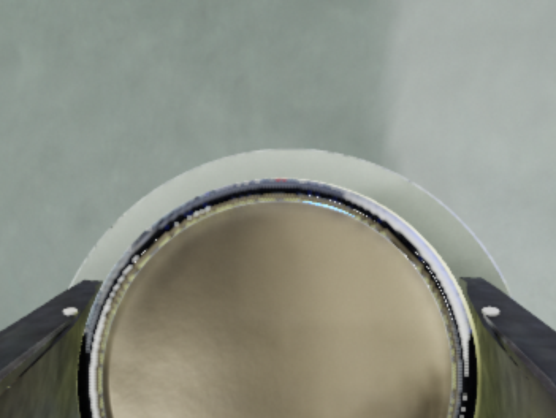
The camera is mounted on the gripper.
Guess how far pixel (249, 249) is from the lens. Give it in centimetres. Approximately 10.5 centimetres.
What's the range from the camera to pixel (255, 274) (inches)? Approximately 4.1 inches.
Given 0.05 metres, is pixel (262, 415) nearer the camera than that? No.
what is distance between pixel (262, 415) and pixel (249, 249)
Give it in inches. Approximately 0.7 inches.
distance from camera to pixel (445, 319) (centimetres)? Approximately 10.4 centimetres.
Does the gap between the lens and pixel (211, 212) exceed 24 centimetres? No.
